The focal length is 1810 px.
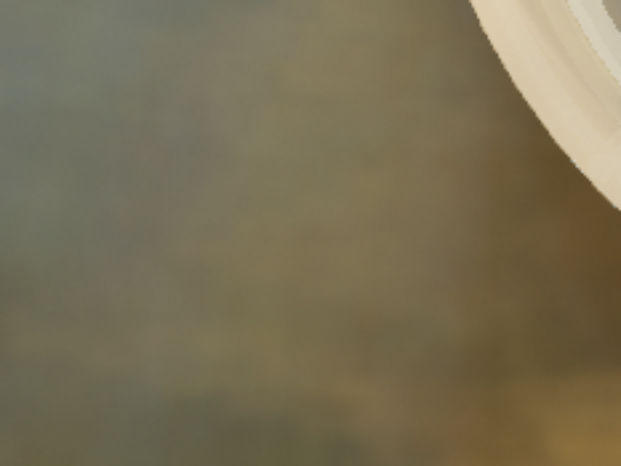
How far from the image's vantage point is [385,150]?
13.3 cm

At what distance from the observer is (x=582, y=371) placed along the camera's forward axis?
132 mm

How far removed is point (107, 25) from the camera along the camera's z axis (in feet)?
0.442

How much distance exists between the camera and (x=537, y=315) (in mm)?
132

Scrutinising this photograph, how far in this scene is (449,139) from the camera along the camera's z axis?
0.437 ft

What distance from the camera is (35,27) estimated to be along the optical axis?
13.5 cm

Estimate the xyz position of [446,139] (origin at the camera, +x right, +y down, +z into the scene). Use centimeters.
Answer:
(1.0, -0.7, 13.3)

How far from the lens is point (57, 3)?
135mm

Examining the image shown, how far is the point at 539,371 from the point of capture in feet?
0.432

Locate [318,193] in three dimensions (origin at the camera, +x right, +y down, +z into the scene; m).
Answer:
(0.001, -0.003, 0.133)

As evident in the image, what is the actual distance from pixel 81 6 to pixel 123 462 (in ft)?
0.111

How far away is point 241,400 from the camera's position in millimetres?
132

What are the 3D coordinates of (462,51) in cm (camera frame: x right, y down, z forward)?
(1.1, -1.3, 13.4)

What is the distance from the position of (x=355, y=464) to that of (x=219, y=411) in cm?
1.1
